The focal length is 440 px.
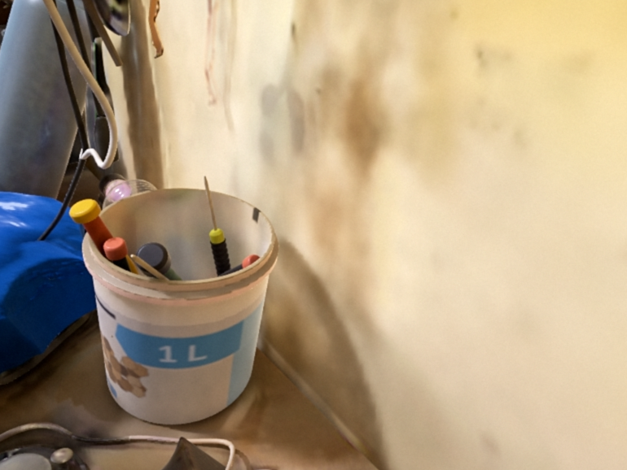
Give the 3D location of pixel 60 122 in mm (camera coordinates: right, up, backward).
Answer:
(-269, 120, -474)

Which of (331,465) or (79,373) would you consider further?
(79,373)

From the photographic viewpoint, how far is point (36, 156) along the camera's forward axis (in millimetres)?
472

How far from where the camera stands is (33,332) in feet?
1.048

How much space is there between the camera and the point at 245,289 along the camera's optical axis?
282mm

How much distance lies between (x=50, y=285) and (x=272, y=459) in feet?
0.684

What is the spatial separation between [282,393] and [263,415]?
1.02 inches

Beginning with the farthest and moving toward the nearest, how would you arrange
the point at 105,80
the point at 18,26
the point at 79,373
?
1. the point at 18,26
2. the point at 79,373
3. the point at 105,80

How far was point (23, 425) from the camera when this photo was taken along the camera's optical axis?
0.311 meters

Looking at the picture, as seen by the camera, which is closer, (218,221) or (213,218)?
(213,218)

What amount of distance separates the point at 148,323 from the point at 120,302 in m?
0.021

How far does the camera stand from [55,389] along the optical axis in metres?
0.342

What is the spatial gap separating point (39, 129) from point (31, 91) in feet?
0.126

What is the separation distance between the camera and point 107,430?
0.322m

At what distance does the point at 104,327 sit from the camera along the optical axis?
11.87 inches

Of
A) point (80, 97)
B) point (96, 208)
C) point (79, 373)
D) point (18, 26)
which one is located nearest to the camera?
point (96, 208)

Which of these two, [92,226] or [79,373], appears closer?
[92,226]

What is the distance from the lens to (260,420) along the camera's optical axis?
1.137 ft

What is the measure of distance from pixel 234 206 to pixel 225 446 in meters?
0.177

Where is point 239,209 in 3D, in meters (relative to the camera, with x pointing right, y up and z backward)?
(-0.060, 0.021, -0.358)

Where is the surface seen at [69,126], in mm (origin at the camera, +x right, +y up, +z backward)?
(-266, 119, -486)

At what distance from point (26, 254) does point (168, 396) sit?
14.8 centimetres

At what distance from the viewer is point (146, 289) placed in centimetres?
26.1
